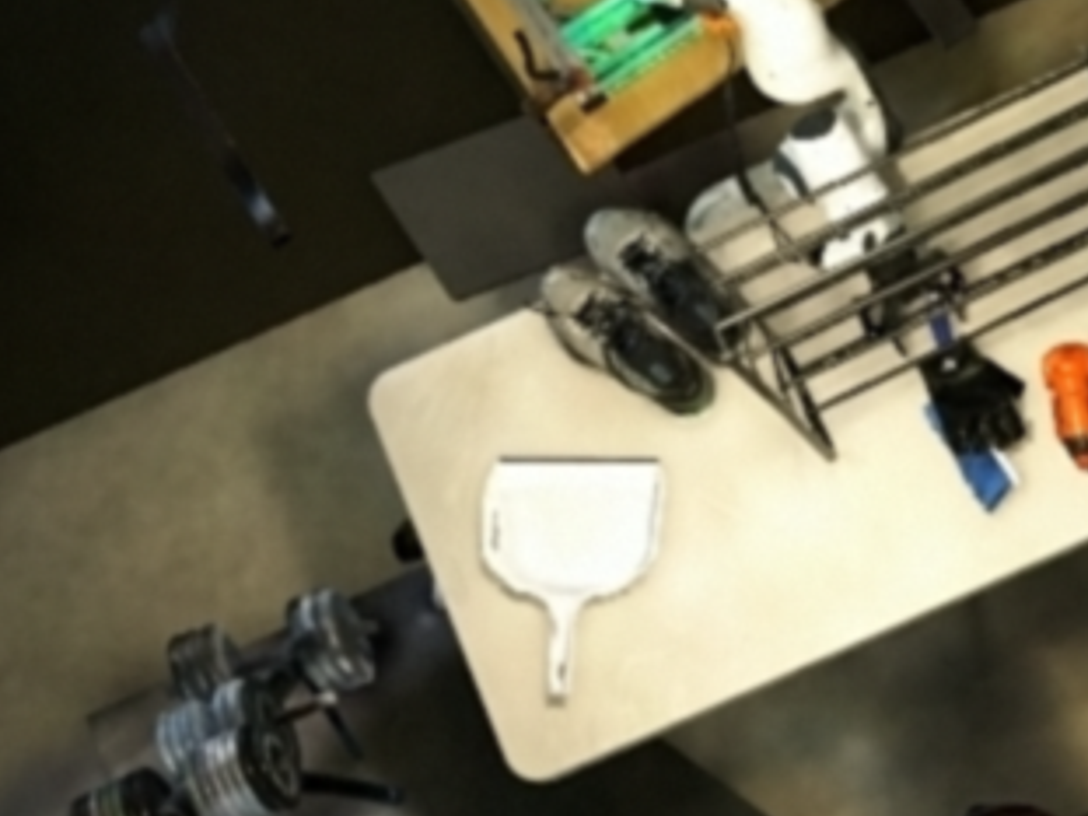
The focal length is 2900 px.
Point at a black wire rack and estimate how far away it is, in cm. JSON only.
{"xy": [760, 320], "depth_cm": 375.2}
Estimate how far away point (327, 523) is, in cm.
493.8
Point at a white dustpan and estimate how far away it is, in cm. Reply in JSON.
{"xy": [603, 530], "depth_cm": 398.5}
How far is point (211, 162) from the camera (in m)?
5.059
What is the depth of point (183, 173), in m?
5.063
